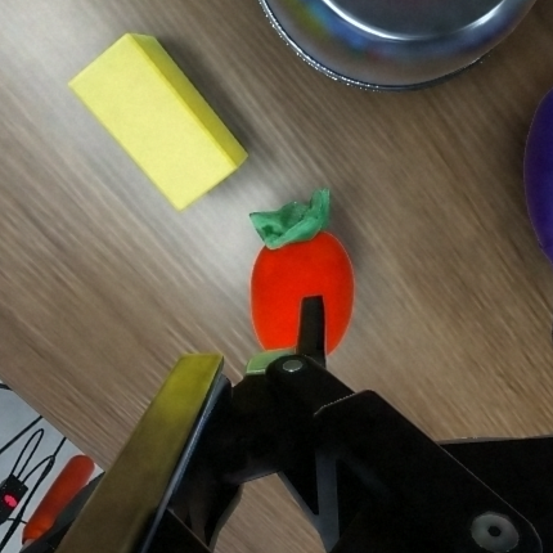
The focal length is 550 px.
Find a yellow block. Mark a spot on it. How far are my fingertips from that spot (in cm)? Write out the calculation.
Where the fingertips would meet: at (436, 306), depth ≈ 17.0 cm
Yellow block: at (129, 99), depth ≈ 19.5 cm
Forward = object depth - fingertip depth = 19.5 - 17.0 = 2.5 cm
Right of the fingertips ≈ -10.5 cm
Down from the fingertips ≈ -7.0 cm
Total distance = √(forward² + right² + down²) = √(2.5² + (-10.5)² + (-7.0)²) = 12.9 cm
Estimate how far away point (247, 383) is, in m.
0.12
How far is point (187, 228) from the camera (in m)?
0.24
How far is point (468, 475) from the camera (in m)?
0.08
